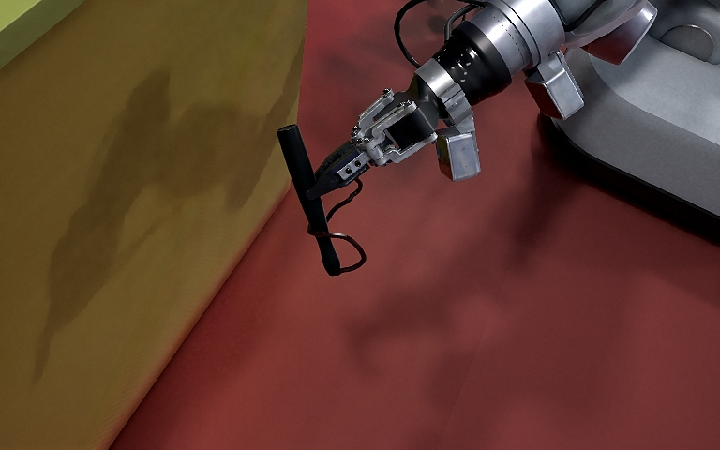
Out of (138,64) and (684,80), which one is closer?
(138,64)

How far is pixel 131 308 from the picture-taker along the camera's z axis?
0.791m

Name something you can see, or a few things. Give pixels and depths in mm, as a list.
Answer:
- dark brown jump rope (327, 234): 556 mm

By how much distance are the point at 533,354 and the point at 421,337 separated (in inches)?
8.21

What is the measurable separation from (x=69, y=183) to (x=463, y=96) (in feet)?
1.130

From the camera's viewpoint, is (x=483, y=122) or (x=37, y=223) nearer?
(x=37, y=223)

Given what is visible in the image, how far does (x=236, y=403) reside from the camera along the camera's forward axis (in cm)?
101.6

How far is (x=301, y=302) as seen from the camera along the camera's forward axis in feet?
3.696

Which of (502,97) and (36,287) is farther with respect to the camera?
(502,97)

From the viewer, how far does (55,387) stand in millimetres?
695

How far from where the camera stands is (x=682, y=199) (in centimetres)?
127.3

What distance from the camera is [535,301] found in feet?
3.939

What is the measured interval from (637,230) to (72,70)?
3.870 ft

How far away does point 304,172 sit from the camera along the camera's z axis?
54.2cm

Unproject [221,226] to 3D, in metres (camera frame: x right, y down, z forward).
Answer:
(-0.213, 0.002, 0.969)

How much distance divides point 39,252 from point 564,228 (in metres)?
1.032

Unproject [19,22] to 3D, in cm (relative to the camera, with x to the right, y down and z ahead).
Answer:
(-20.3, -12.1, 37.5)

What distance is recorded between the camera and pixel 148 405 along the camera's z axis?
99.4 centimetres
